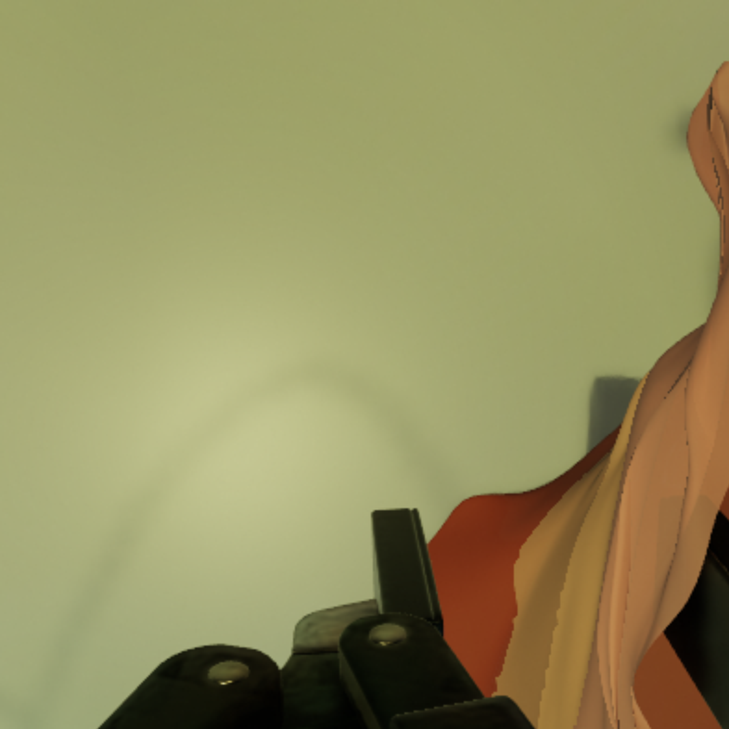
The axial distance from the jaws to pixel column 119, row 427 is 0.136 m.
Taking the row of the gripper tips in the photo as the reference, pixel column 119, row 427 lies above it.
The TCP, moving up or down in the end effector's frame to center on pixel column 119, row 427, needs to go 0.020 m down.
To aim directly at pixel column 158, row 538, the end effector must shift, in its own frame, down.
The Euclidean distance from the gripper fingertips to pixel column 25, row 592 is 0.190 m.
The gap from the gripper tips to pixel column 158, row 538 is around 0.159 m.
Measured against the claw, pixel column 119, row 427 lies left.
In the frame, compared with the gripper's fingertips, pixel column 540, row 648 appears lower.
